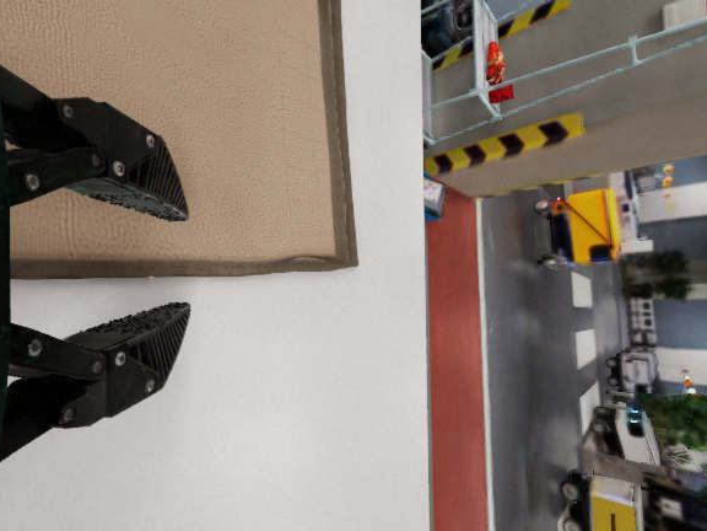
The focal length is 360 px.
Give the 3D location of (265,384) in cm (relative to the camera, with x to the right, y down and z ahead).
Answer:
(-6.8, 9.0, 26.6)

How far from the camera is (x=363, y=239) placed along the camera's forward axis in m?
0.374

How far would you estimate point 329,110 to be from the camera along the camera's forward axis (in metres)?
0.338

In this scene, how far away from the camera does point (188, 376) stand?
22.0 centimetres

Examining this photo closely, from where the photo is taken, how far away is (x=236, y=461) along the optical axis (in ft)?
0.793

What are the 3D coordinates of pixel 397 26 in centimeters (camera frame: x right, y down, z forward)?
(5.3, -30.4, 45.9)

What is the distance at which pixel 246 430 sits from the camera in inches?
9.82

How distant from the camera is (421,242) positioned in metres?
0.467

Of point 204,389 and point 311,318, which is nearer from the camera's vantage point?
point 204,389

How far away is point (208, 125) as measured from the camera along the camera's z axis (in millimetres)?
238

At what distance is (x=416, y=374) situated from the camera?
43.5 cm

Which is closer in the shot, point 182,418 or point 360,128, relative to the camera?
point 182,418

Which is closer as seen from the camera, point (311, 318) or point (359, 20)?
point (311, 318)

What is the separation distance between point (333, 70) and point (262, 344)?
26.6 centimetres

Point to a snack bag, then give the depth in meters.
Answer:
(490, 76), 1.801 meters

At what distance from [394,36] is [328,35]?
0.484 feet

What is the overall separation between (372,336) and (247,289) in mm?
160

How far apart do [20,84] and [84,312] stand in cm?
13.3
